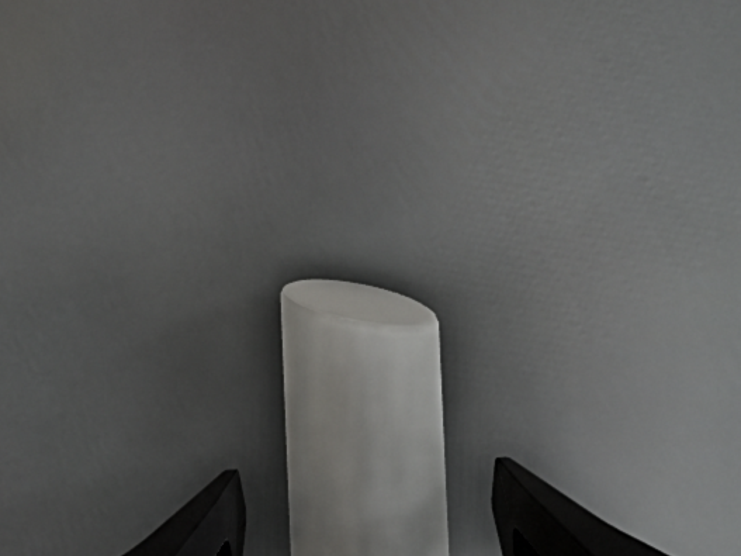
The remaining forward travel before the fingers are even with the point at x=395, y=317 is 0.6cm.
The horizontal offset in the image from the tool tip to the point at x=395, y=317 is 0.5cm right.
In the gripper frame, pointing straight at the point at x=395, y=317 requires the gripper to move up.
